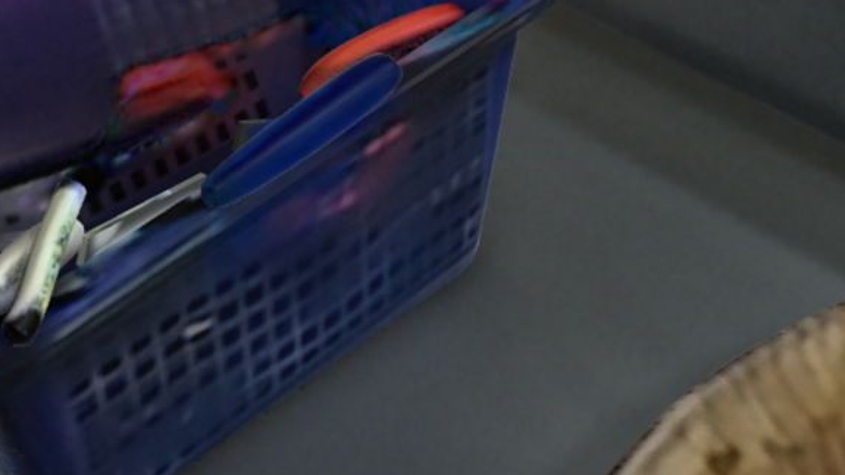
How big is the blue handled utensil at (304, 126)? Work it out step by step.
Actual size ~ 7.9 cm
Endpoints: (201, 191), (399, 67)
Size in pixels = sqrt((399 - 201)**2 + (191 - 67)**2) = 234 px
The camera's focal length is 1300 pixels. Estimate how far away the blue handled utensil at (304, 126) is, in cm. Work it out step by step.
Distance = focal length * actual size / size in pixels = 1300 * 7.9 / 234 = 43.9 cm
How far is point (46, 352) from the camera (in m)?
0.390
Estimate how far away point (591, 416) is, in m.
0.513
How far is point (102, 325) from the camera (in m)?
0.404
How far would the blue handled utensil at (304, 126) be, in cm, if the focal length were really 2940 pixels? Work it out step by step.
Distance = focal length * actual size / size in pixels = 2940 * 7.9 / 234 = 99.3 cm
